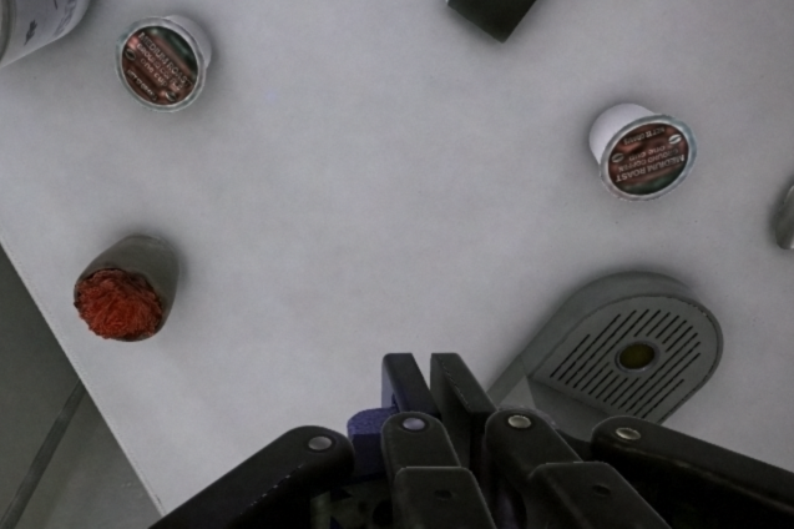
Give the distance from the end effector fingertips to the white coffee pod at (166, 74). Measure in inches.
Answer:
The fingertips are 9.7 inches from the white coffee pod at (166, 74).
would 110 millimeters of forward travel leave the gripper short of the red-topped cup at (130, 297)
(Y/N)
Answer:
Y
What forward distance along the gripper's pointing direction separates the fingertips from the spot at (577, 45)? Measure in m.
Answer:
Close to 0.224 meters.
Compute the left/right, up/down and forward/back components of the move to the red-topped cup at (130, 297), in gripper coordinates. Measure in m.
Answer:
The fingertips will meet the red-topped cup at (130, 297) after a gripper-frame move of 0.134 meters to the left, 0.046 meters down and 0.238 meters forward.
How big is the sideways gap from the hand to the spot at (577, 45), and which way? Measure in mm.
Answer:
Maybe 131 millimeters to the right.
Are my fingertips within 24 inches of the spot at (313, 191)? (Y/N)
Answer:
Y
